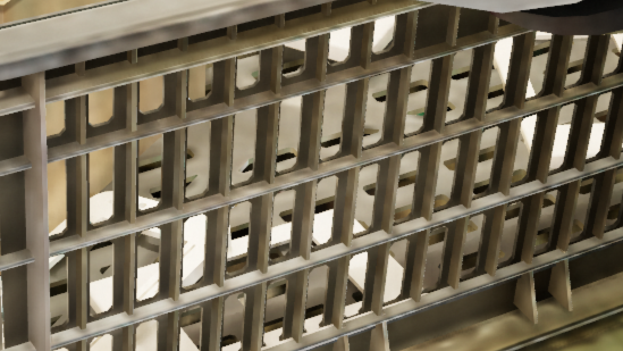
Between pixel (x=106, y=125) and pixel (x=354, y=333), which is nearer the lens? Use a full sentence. When pixel (x=354, y=333) and pixel (x=106, y=125) are compared by distance to the camera, the closer is pixel (x=106, y=125).
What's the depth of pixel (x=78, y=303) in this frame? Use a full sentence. Pixel (x=78, y=303) sits 67.2 centimetres from the camera.
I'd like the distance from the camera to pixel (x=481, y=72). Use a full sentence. Looking through the camera, pixel (x=481, y=72) is about 70.9 centimetres away.
